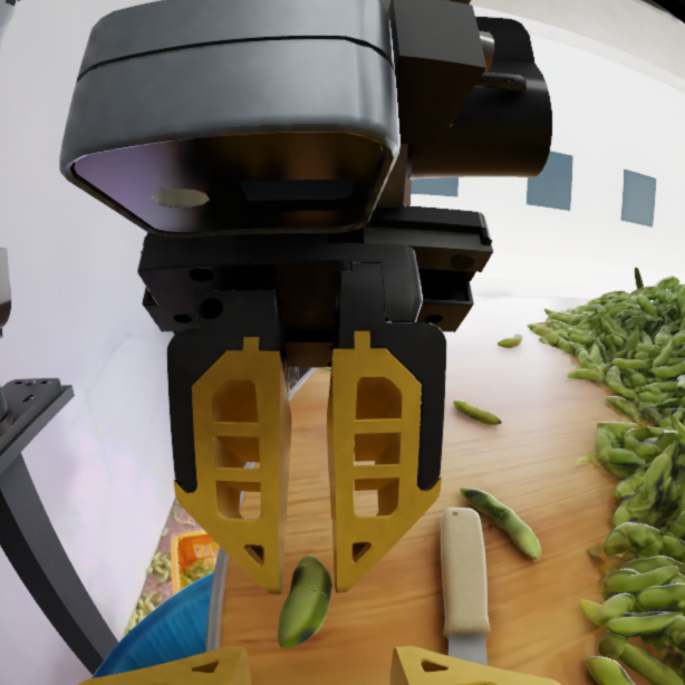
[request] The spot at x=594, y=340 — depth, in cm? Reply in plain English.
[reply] Somewhere near 45.4 cm.
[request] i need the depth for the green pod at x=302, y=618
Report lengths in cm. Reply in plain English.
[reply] Estimated at 8.3 cm.
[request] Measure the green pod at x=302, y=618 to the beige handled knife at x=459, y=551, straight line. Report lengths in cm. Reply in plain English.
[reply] Around 12.1 cm, point to point.
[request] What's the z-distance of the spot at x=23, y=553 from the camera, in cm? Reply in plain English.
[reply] It's roughly 26.6 cm from the lens.
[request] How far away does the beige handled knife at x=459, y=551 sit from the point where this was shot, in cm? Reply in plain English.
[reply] Looks like 17.8 cm.
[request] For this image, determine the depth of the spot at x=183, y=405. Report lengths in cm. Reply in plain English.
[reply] Depth: 9.1 cm.
